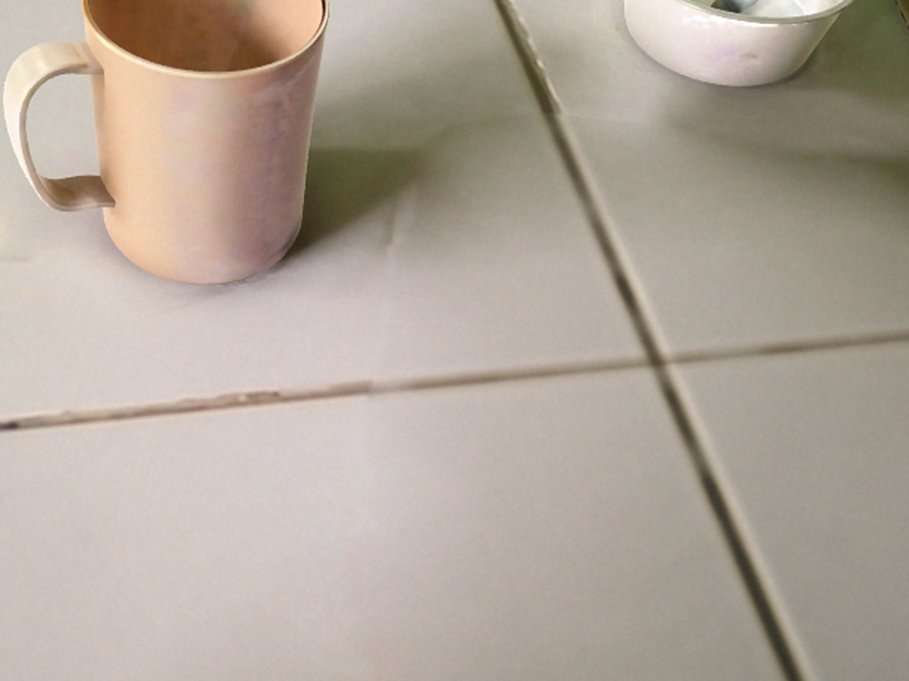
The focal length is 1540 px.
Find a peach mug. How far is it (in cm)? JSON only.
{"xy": [204, 87], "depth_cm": 49.3}
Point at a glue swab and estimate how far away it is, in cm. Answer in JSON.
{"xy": [727, 2], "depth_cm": 70.1}
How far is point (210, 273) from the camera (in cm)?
55.9
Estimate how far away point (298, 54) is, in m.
0.502
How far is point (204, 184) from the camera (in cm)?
52.5
